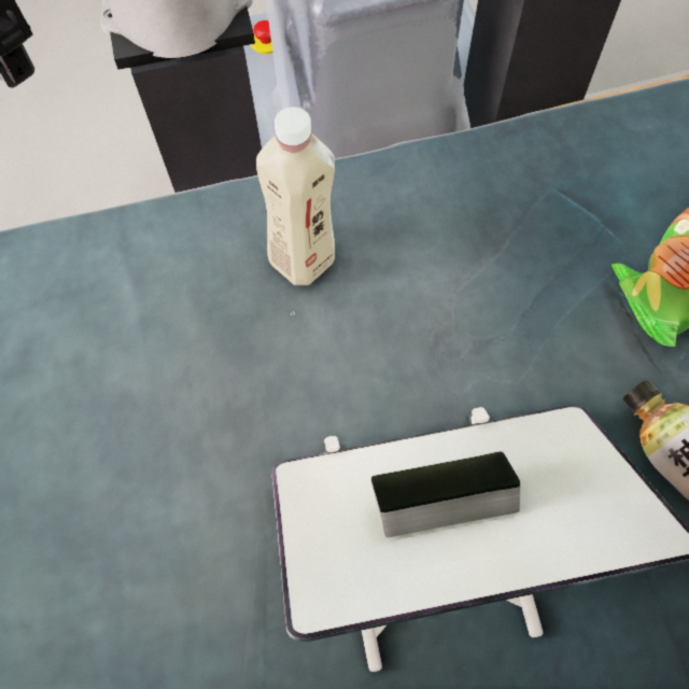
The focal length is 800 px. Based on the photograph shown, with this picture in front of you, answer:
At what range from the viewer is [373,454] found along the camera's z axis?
0.730 meters

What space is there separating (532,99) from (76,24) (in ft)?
4.295

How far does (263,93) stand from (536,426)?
955mm

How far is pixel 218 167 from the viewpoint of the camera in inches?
45.88

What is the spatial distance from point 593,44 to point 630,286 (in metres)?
0.486

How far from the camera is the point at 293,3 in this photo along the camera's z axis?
1.076 m

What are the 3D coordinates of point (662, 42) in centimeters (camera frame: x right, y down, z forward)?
(77.2, -73.3, 193.3)

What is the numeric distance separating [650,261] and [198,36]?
578 millimetres

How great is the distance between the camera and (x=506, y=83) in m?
1.147

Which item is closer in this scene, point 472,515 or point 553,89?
point 472,515

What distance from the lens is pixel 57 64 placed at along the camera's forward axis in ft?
6.349

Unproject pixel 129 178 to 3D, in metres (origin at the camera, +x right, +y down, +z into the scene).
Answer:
(-0.485, -0.375, 1.797)

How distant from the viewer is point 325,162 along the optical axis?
0.695 m

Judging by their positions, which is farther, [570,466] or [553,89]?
[553,89]

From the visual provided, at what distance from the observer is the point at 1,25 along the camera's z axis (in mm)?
478

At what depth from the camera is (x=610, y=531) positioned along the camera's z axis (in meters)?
0.592

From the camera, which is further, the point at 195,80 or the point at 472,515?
the point at 195,80
